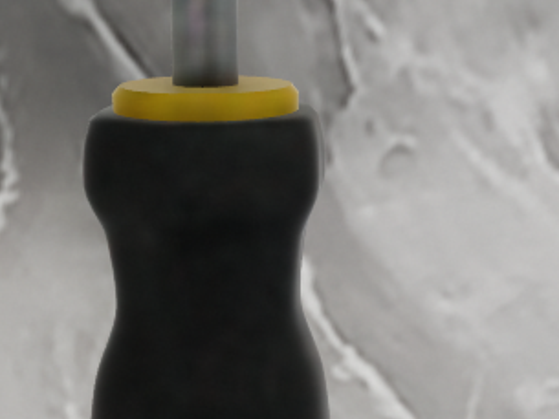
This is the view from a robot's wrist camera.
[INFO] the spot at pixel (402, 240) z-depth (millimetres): 153
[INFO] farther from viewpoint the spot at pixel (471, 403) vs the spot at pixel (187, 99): spot at pixel (471, 403)
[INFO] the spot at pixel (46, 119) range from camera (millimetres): 144
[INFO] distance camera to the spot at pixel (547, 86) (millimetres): 151
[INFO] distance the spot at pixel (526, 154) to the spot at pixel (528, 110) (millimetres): 7
